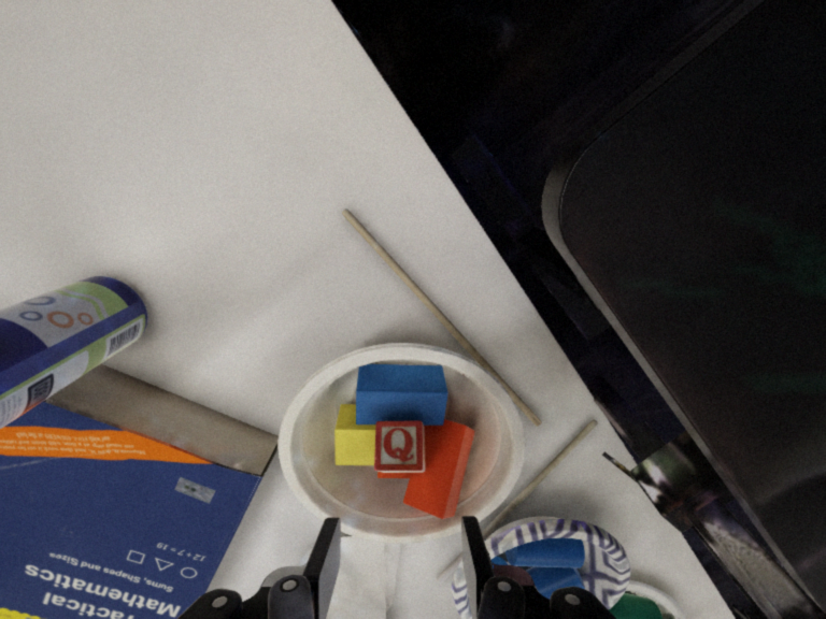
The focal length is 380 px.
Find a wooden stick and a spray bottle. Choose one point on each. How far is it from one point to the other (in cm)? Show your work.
Wooden stick: at (516, 399), depth ≈ 29.0 cm
Spray bottle: at (51, 339), depth ≈ 19.2 cm
Offset in the image plane ≈ 26.8 cm
Depth offset = 29.0 − 19.2 = 9.8 cm
Total distance = √(offset in the image plane² + depth offset²) = √(26.8² + 9.8²) = 28.5 cm
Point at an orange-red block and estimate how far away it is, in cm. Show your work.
Position in the image: (443, 475)
Edges: (427, 512), (453, 421)
Size in the image = √((453 − 427)² + (512 − 421)²) = 95 px
Actual size ≈ 6.0 cm
Distance from the camera = focal length × actual size / size in the image = 380 × 6.0 / 95 = 24.0 cm
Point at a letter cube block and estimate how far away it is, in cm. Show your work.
Position in the image: (392, 435)
Edges: (399, 421), (399, 472)
Size in the image = 472 − 421 = 51 px
Actual size ≈ 3.0 cm
Distance from the camera = focal length × actual size / size in the image = 380 × 3.0 / 51 = 22.4 cm
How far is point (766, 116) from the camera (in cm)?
9.9
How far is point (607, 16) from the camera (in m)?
0.836
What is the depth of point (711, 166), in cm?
10.3
